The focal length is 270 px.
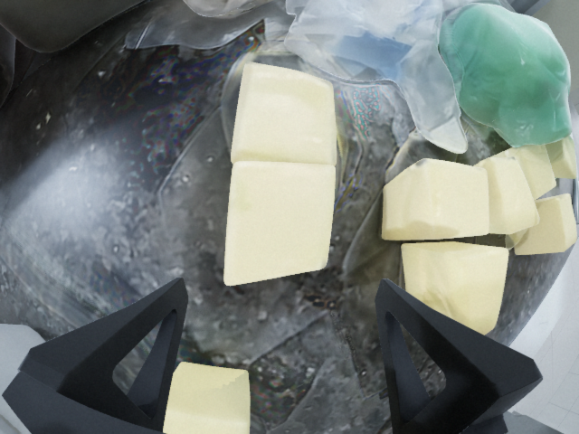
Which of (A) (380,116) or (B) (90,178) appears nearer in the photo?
(B) (90,178)

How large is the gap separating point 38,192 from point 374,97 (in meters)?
0.395

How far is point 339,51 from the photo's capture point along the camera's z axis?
0.816 feet

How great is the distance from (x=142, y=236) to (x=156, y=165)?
0.068 meters

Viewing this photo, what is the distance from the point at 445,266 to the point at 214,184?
8.22 inches

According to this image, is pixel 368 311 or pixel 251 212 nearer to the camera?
pixel 251 212

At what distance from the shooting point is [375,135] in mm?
263

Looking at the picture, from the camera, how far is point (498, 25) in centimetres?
16.9

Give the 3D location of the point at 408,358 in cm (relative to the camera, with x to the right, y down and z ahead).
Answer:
(4.8, 5.7, 9.0)

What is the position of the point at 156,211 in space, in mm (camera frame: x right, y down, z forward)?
(-122, -5, 224)

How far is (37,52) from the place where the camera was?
21.5cm

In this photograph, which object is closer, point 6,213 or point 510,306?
point 6,213

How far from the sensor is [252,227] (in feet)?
0.484

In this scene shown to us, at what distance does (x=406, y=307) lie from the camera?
3.31 inches

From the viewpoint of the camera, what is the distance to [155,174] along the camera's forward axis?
0.227 metres

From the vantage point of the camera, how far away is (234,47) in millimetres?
252

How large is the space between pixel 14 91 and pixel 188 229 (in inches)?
14.23
